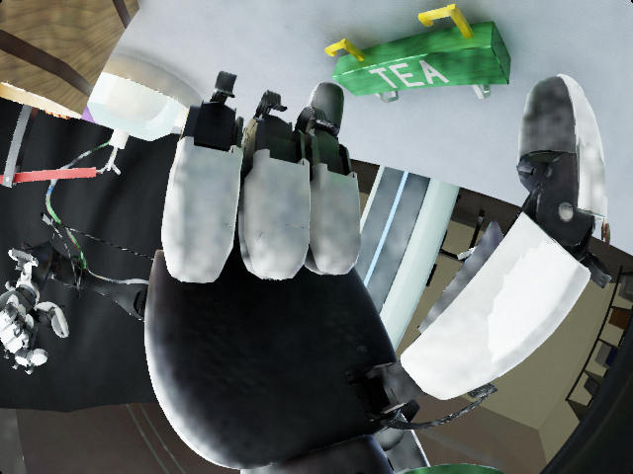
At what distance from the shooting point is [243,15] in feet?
0.334

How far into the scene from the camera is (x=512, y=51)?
0.214 feet

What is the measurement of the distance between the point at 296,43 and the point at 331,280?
4.88 inches

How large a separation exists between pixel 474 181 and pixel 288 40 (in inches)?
7.93

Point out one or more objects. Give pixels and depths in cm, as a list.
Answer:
- green slat [386,68]: 9.7 cm

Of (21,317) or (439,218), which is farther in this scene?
(439,218)

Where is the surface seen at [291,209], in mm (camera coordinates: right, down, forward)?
(-6, -7, 65)

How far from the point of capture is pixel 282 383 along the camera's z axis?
0.067 meters

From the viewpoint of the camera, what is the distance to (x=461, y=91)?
0.355ft

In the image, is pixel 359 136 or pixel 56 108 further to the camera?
pixel 359 136

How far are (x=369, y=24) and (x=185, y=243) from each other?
4.33 inches

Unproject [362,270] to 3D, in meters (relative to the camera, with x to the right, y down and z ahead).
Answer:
(0.090, 0.065, 0.525)

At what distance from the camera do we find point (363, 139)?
245mm

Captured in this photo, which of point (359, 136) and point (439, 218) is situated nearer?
point (359, 136)

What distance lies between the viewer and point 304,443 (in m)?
0.056

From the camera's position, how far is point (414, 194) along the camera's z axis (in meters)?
0.486

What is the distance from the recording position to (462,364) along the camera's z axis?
5.0 cm

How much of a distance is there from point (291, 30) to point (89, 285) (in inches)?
23.54
